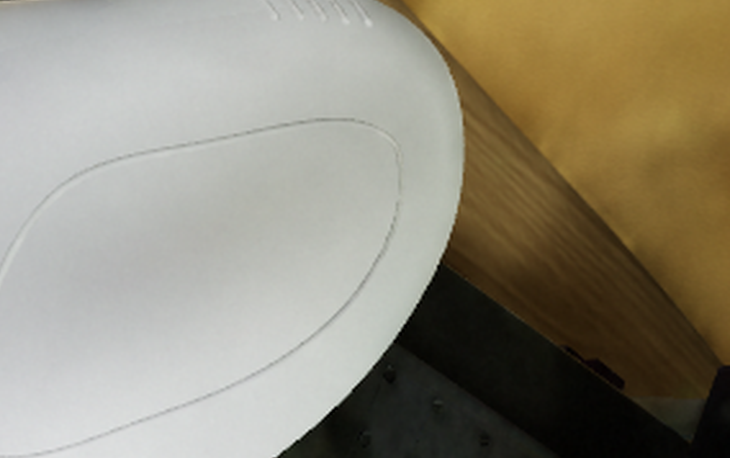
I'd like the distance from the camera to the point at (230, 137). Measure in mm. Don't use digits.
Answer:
Two hundred ninety-five millimetres.
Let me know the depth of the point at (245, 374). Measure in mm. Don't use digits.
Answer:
Three hundred seven millimetres.
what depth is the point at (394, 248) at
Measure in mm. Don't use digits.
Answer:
Three hundred thirty-one millimetres.
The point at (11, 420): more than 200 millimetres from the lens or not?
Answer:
Yes.
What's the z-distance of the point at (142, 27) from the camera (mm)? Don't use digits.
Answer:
Two hundred eighty-eight millimetres.
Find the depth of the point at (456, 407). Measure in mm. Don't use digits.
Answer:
Five hundred eighty-seven millimetres.
